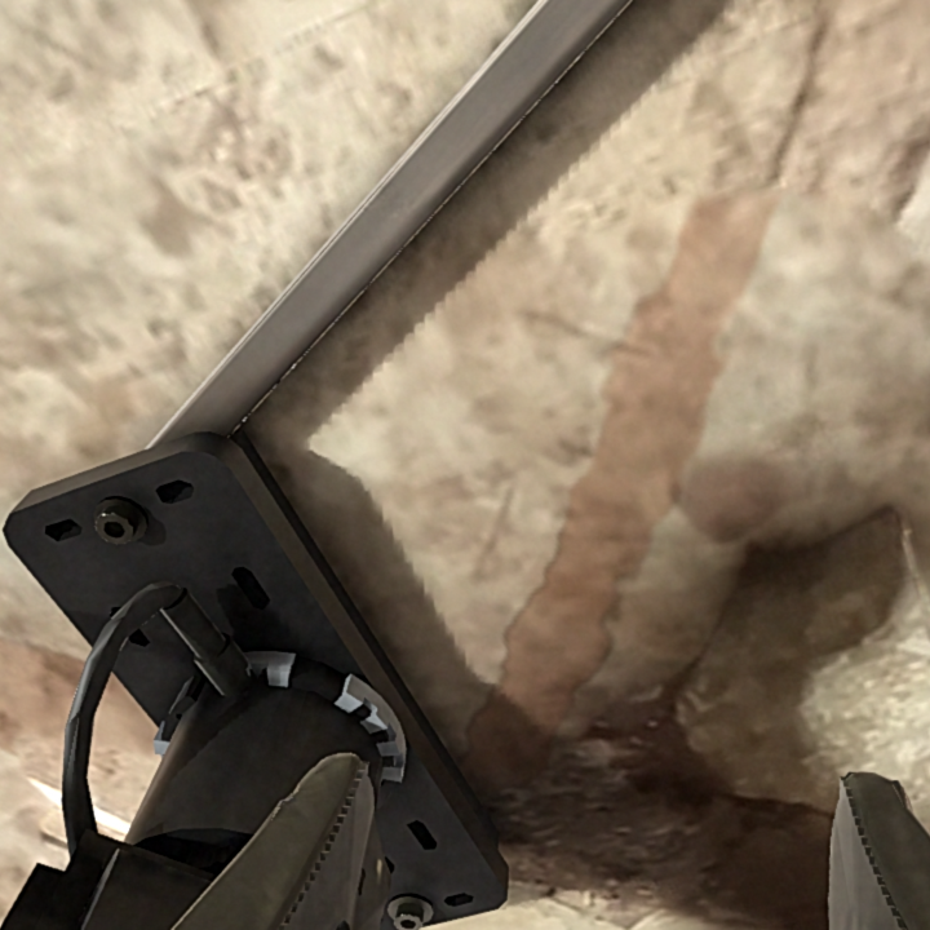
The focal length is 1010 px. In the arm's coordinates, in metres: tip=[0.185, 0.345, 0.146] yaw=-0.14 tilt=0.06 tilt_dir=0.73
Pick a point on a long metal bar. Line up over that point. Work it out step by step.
Long metal bar: pixel (517, 66)
Where the gripper would land: (594, 224)
Gap right in the image ≈ -0.017 m
Gap up in the image ≈ 0.039 m
Image right, in the arm's axes = (cos(yaw), sin(yaw)) = (cos(-0.14), sin(-0.14)) = (0.990, -0.140)
Image up, in the arm's axes = (-sin(yaw), cos(yaw)) = (0.140, 0.990)
Move = gap right · image right + gap up · image up = -0.017 · (0.990, -0.140) + 0.039 · (0.140, 0.990) = (-0.011, 0.041) m
Target = tip + move = (0.185, 0.345) + (-0.011, 0.041) = (0.174, 0.386) m
Distance to move = √((-0.011)² + 0.041²) = 0.042 m
Lined up before the move (within 0.02 m)? 0.042 ≥ 0.02, so no
